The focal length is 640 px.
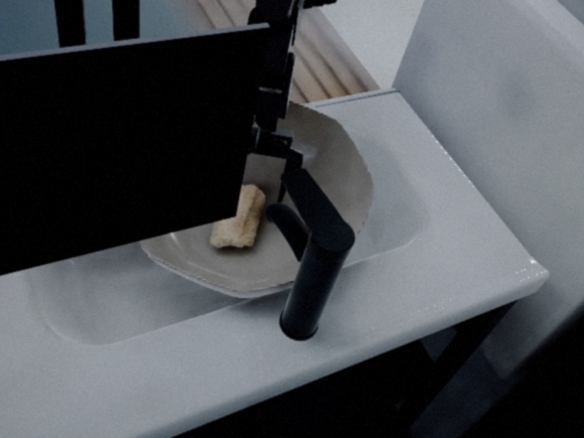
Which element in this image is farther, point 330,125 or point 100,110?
point 330,125

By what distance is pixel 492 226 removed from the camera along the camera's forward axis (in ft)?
2.954

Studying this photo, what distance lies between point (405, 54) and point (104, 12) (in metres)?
1.581

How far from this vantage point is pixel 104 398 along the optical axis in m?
0.646

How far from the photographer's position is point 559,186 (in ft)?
2.845

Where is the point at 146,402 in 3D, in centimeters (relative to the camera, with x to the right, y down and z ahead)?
(-14.8, 18.7, 65.2)

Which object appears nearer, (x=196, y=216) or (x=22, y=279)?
(x=196, y=216)

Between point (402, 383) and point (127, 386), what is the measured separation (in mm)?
579

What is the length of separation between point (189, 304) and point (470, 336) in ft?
1.413

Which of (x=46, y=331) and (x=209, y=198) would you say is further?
(x=46, y=331)

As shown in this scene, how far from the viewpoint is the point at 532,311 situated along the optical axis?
0.968 m

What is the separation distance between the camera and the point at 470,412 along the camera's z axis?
1280 mm

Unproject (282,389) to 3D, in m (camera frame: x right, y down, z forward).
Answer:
(-0.010, 0.190, 0.707)

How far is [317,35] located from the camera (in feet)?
8.186

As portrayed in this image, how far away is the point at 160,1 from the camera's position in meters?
2.443

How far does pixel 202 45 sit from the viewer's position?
24.8cm

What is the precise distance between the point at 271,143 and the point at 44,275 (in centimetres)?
32.3
